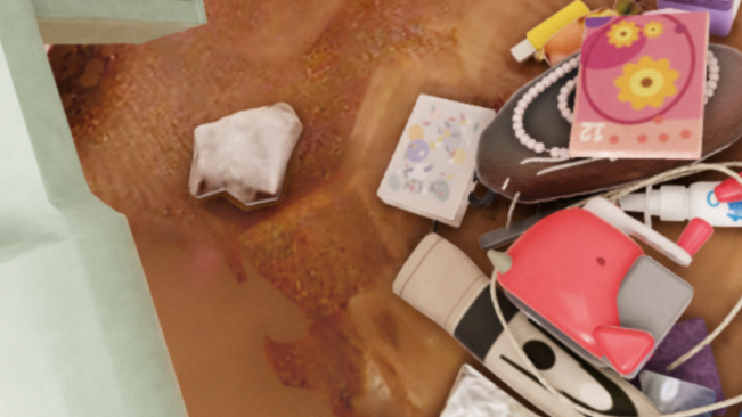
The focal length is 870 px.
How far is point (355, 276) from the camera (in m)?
0.568
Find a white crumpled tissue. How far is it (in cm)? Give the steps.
Pixel: (237, 163)
Opposite edges: (193, 146), (289, 156)
Size in the image = √((289 - 193)² + (156 - 146)²) = 97 px
Actual size ≈ 7.1 cm
Depth = focal length × actual size / size in the image = 870 × 7.1 / 97 = 63.7 cm
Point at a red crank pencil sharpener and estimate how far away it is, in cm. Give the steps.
Pixel: (612, 280)
Opposite edges: (545, 217), (681, 315)
Size in the image = √((681 - 545)² + (315 - 217)²) = 168 px
Actual size ≈ 8.5 cm
Depth = focal length × actual size / size in the image = 870 × 8.5 / 168 = 44.0 cm
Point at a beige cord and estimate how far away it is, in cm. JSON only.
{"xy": [682, 172], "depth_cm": 50.3}
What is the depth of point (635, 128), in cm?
46.4
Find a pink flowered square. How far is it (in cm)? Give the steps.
Pixel: (636, 119)
Opposite edges: (578, 80), (705, 88)
Size in the image = √((705 - 578)² + (88 - 80)²) = 127 px
Actual size ≈ 6.8 cm
Depth = focal length × actual size / size in the image = 870 × 6.8 / 127 = 46.6 cm
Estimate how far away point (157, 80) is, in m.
0.679
